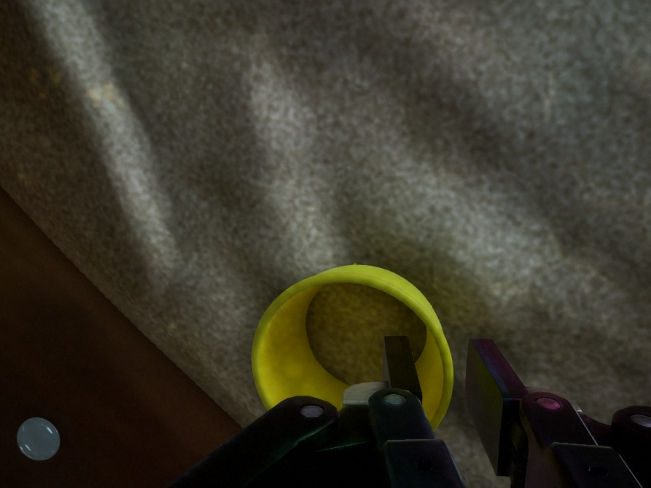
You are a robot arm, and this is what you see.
nearer to lens (the point at (436, 9) / the yellow bowl at (297, 371))	The point at (436, 9)
nearer to lens (the point at (114, 347) / the point at (248, 4))	The point at (248, 4)
nearer to lens (the point at (241, 360) / the point at (570, 45))	The point at (570, 45)
nearer to lens (the point at (221, 127) / the point at (629, 223))	The point at (629, 223)
range the yellow bowl at (297, 371) to the point at (248, 4)	11.9 centimetres
3D distance between the point at (570, 45) and the point at (221, 127)	10.8 centimetres
the point at (241, 360) / the point at (436, 9) distance	13.3 centimetres
